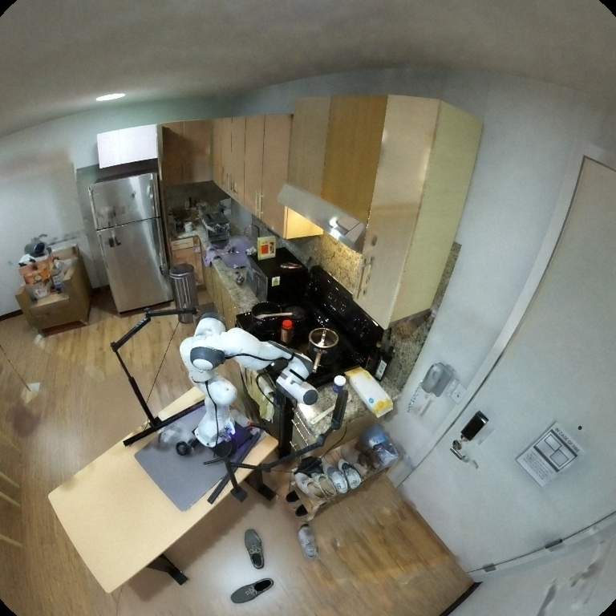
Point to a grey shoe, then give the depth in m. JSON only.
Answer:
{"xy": [243, 596], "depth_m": 1.141}

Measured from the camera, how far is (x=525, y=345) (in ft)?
3.010

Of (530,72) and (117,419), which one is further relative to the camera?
(117,419)

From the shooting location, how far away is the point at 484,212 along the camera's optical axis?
3.186 feet

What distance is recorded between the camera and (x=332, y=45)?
85.7 centimetres

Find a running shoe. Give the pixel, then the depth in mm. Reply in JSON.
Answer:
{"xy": [308, 537], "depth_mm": 1517}

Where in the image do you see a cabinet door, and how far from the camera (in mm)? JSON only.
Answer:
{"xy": [416, 131], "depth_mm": 799}

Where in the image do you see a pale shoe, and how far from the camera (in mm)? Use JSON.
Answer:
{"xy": [302, 481], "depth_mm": 1499}

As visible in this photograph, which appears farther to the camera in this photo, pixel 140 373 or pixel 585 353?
pixel 140 373

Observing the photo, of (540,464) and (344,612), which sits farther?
(344,612)

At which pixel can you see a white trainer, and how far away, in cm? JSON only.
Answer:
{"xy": [342, 486], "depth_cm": 151.5}

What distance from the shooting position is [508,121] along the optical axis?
74.0cm

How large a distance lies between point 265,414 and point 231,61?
6.959 feet

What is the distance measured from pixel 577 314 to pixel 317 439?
1.413 m

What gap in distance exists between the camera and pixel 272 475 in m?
1.957

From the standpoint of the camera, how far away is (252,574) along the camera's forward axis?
51.56 inches

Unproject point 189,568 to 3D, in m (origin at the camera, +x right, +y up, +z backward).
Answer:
(-0.779, -1.714, -1.267)

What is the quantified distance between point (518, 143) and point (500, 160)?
105mm

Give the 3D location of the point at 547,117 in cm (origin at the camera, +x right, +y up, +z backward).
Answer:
(81.8, 65.1, -60.4)

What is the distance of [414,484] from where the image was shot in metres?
1.693

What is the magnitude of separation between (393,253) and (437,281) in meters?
0.323

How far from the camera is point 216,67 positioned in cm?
131.3
